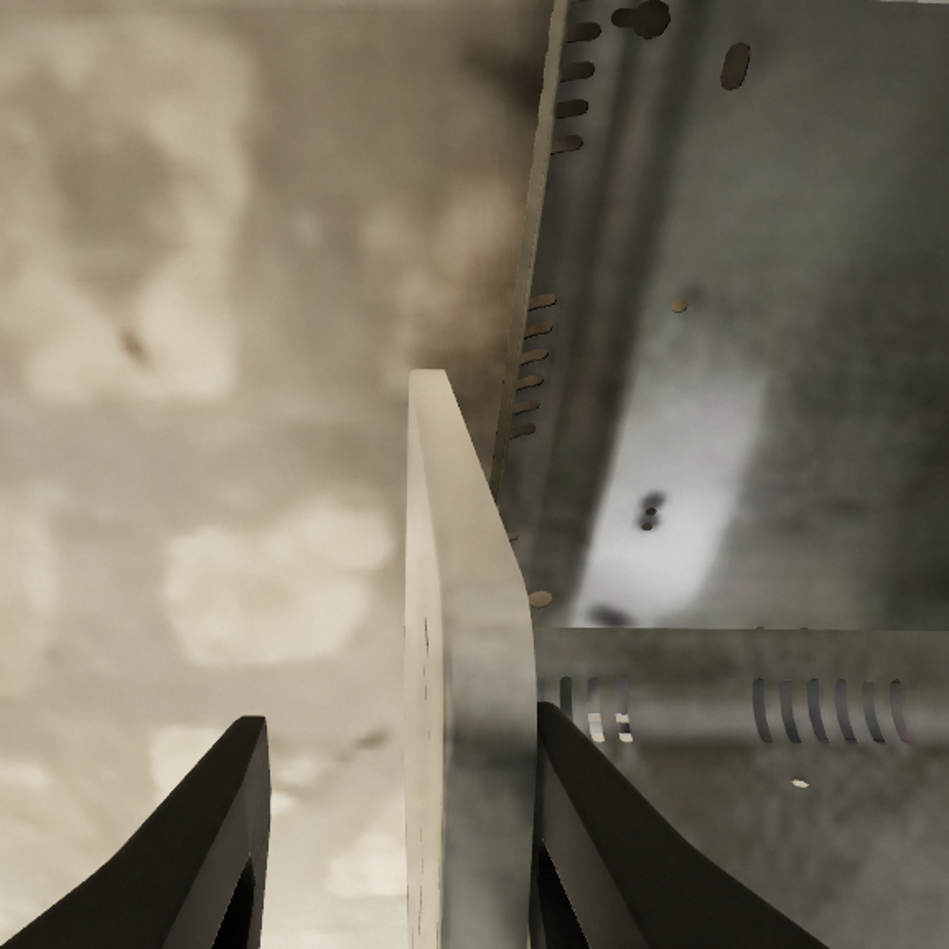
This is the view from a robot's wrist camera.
For the fingertips to be even with pixel column 771, row 402, the arm must advance 7 inches.
Aiming the tool tip at pixel column 920, row 22 without moving forward requires 5 inches right and 3 inches up.
The approach-axis offset between the TCP and pixel column 920, row 22 is 6 inches.
I need to move sideways to line up with pixel column 771, row 402, and the move is 4 inches right.
